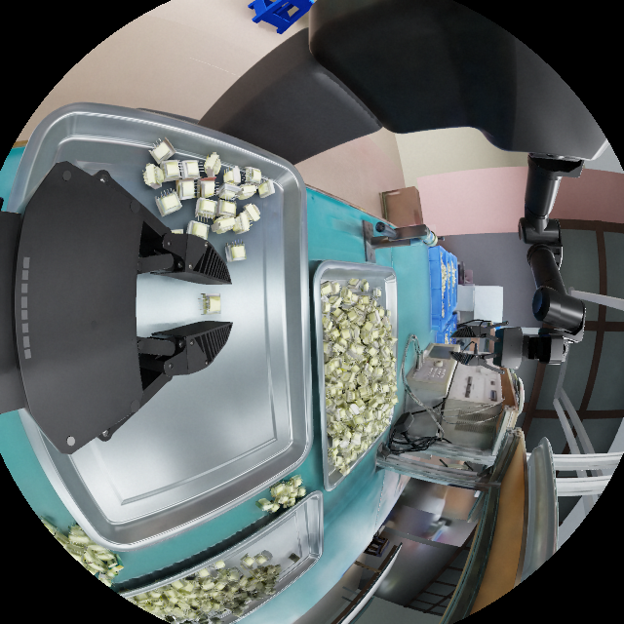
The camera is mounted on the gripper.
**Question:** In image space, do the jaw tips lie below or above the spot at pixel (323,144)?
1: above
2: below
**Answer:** 2: below

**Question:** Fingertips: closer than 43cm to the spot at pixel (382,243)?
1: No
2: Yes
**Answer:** 2: Yes

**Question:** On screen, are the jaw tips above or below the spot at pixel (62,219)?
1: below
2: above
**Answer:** 1: below

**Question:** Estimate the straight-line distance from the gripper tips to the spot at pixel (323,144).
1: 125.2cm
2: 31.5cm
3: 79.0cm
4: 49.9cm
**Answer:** 2: 31.5cm

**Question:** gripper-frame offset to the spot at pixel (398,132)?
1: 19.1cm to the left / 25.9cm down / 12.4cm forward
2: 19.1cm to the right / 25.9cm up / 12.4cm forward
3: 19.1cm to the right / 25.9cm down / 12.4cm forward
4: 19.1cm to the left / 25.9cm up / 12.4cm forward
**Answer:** 2: 19.1cm to the right / 25.9cm up / 12.4cm forward

